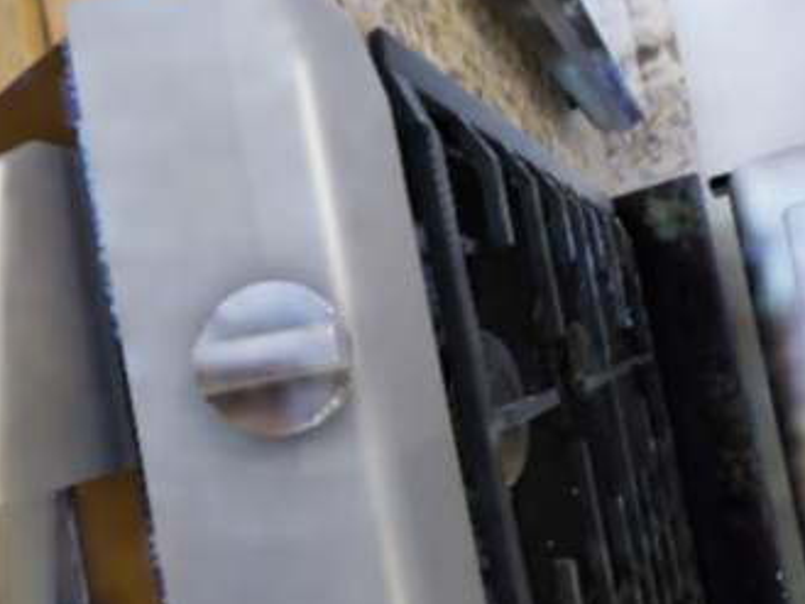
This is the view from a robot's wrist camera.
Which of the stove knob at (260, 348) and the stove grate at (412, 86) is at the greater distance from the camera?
The stove grate
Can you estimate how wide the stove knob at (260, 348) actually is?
44 mm
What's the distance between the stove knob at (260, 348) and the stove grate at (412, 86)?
160 mm
